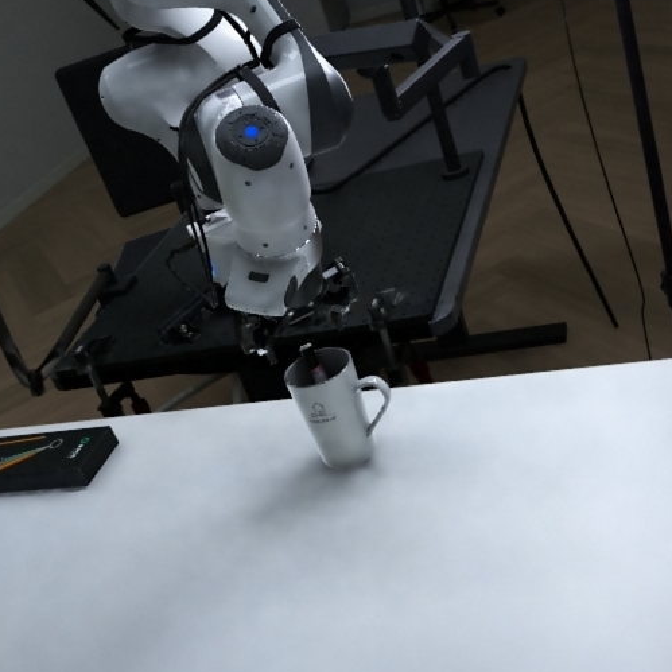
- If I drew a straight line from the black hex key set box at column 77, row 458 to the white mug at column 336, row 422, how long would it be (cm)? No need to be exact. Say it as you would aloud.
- Forty-two centimetres
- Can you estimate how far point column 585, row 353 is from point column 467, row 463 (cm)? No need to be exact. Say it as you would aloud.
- One hundred fifty-two centimetres
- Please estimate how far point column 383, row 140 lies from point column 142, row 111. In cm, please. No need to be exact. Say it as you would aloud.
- Eighty-two centimetres
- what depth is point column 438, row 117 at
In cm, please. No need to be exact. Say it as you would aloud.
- One hundred seventy-four centimetres
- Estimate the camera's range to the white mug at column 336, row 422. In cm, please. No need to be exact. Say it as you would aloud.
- One hundred seventeen centimetres
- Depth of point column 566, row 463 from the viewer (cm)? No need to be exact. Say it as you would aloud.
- One hundred nine centimetres
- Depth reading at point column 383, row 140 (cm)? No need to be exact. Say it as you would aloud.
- Two hundred fourteen centimetres
